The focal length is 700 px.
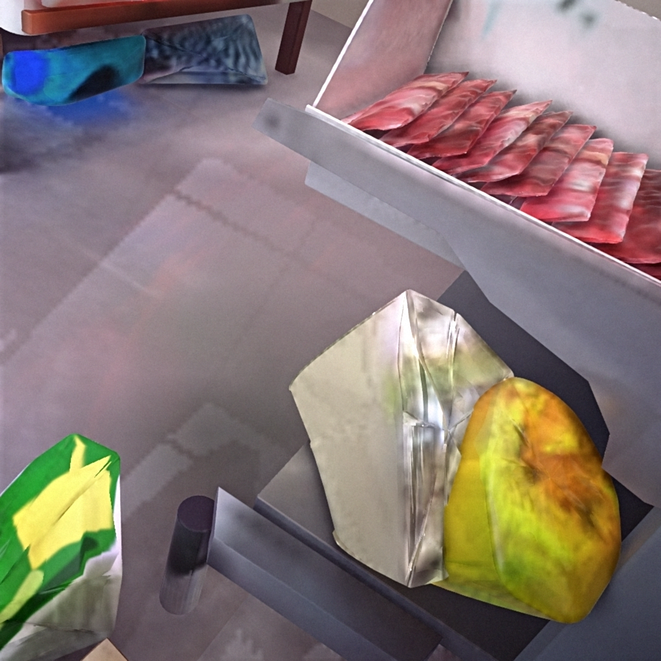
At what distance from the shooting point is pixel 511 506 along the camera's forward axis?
364mm

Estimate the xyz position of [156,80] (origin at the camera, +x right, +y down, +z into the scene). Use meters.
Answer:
(-0.337, -0.484, 1.360)

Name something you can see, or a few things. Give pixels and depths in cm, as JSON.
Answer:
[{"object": "pack", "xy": [385, 503], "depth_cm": 43.5}, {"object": "red snack packet", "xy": [430, 84], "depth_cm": 40.6}]

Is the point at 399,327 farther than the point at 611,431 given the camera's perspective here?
Yes

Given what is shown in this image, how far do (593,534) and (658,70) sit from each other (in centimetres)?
27.2

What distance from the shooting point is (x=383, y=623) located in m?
0.482

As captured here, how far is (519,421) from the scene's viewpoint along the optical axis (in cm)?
37.8

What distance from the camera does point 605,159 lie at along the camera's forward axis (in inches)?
15.34

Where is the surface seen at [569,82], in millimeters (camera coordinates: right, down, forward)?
(149, -154, 438)

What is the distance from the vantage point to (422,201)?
1.134ft

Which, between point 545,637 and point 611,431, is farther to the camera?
point 545,637

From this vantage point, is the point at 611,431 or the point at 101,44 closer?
the point at 611,431

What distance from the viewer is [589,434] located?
69.1 centimetres

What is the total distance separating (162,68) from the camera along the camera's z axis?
1327 millimetres

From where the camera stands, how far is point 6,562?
1.588ft

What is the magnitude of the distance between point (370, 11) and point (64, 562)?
40.5 cm

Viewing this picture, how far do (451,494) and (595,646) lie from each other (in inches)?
4.63

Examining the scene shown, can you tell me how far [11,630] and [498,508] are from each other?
34.3cm
